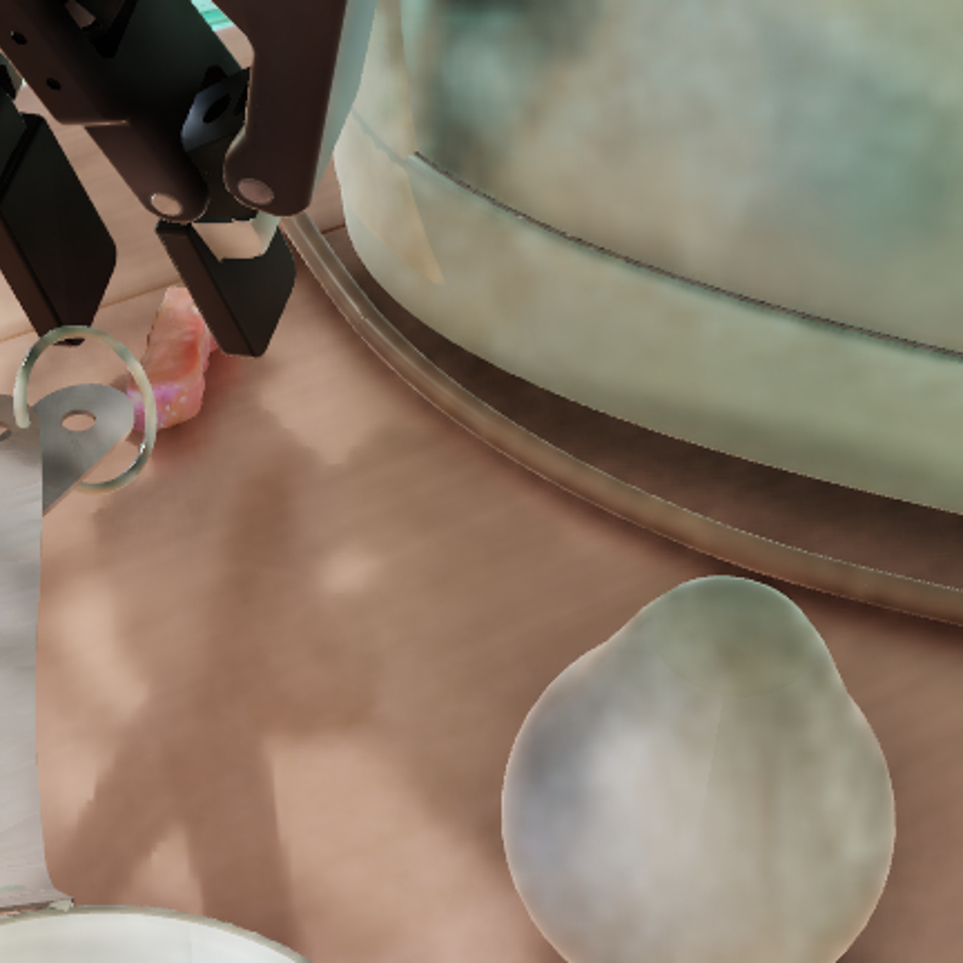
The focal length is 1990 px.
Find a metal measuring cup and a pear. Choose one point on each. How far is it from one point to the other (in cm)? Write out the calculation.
Metal measuring cup: at (10, 591), depth ≈ 28.3 cm
Pear: at (783, 814), depth ≈ 24.2 cm
Difference in the image plane ≈ 10.5 cm
Depth difference = 28.3 - 24.2 = 4.1 cm
Straight-line distance = √(difference in the image plane² + depth difference²) = √(10.5² + 4.1²) = 11.3 cm
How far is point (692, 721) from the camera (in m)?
0.238
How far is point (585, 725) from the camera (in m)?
0.251
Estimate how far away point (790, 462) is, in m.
0.340
